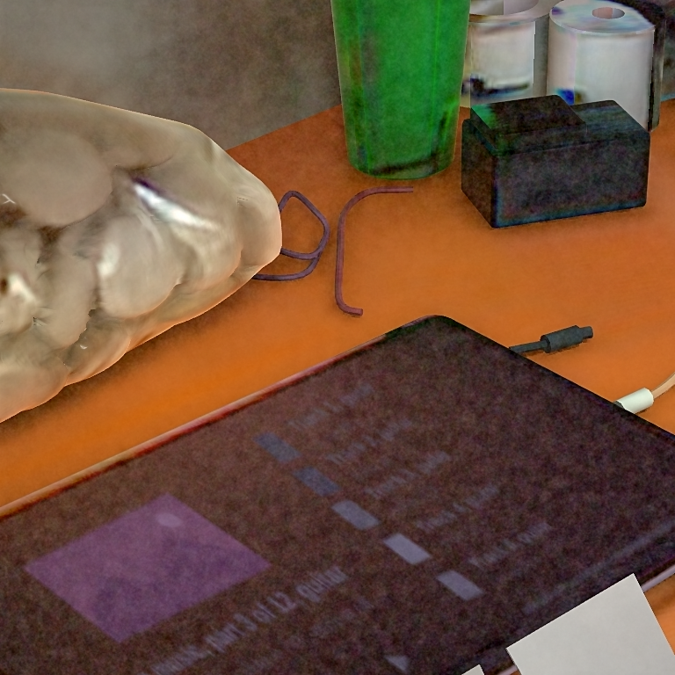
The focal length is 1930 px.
Would you say the tangled purple-grey cable at pixel (317, 256) lies more than 1.4 m from where the camera is? Reply YES or NO. -> NO
distance from camera to the dark grey plug at pixel (573, 335), in m? Round it. -> ~0.76 m
Estimate the real-world distance between the reddish-purple cable at pixel (341, 234) and the tangled purple-grey cable at pixel (317, 256). Give it in m. Round it. -> ~0.02 m
does the small black box at pixel (581, 156) sit further than 2 m away from the lens
Reply YES or NO. -> NO
quick q: point (69, 344) farther from cam than the green cup at pixel (414, 137)? Reply YES or NO. -> NO
does point (443, 146) sit closer to the lens than point (473, 661) does
Reply YES or NO. -> NO
